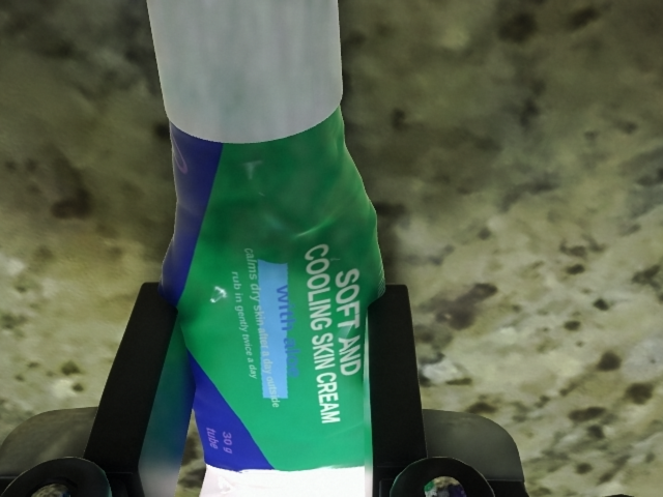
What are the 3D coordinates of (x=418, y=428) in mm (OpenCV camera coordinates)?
(11, 23, 91)

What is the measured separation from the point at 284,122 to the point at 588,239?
0.07 metres

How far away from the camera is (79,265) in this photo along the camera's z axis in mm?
131

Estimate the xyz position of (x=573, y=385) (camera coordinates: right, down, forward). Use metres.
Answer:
(0.050, 0.028, 0.147)

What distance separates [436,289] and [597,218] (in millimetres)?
31

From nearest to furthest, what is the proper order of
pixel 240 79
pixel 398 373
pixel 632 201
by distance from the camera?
pixel 240 79, pixel 398 373, pixel 632 201

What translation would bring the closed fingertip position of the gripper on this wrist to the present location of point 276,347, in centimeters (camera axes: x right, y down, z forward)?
(0.0, 0.3, -1.0)

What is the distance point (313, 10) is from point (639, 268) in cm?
8.4

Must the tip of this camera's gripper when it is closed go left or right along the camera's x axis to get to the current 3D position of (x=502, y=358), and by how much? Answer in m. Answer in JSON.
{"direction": "right", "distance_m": 0.043}

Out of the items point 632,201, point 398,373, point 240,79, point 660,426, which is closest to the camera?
point 240,79

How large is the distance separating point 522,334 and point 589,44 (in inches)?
2.27

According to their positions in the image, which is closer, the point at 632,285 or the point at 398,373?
the point at 398,373

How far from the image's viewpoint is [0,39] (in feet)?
0.35

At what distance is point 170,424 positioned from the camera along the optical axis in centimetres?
10.4

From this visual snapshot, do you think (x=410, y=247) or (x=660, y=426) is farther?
(x=660, y=426)

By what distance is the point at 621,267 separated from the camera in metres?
0.13

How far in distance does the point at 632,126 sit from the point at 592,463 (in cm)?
8.3

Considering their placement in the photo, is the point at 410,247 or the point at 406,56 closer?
the point at 406,56

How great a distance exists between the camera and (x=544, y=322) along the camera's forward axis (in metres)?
0.14

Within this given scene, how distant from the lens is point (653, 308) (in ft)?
0.44

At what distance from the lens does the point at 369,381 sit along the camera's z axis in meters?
0.10

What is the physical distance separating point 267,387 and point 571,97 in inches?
2.67

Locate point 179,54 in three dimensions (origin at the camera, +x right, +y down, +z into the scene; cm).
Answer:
(-1.6, -2.1, 7.6)

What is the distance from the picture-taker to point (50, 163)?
4.68 inches

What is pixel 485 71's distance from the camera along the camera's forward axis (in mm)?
109

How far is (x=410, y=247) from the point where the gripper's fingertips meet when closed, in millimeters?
27

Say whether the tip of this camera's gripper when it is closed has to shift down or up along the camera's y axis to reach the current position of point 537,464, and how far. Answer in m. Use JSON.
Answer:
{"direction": "down", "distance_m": 0.036}
